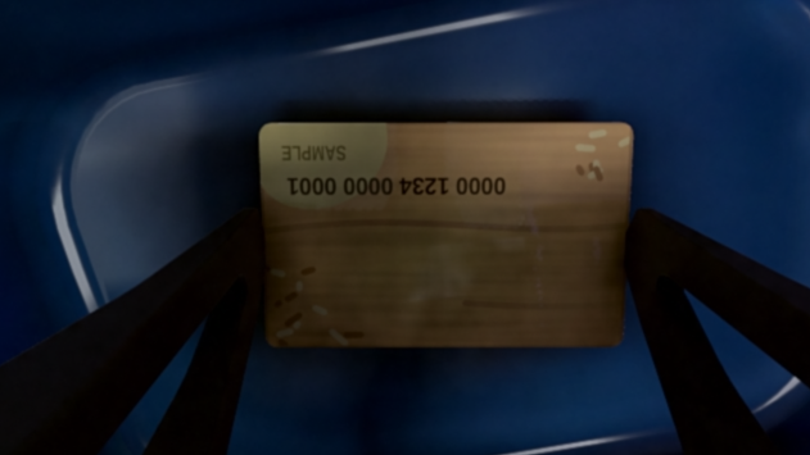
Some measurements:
Q: The wood-patterned credit card near (455, 278), length end to end?
(A) 14.5cm
(B) 8.6cm
A: B
Q: Width of the wood-patterned credit card near (455, 278) greater than 9.3cm?
(A) No
(B) Yes
A: A
Q: What's the distance to the wood-patterned credit card near (455, 278) from the camera position?
(A) 19.1cm
(B) 36.2cm
(C) 10.1cm
A: C
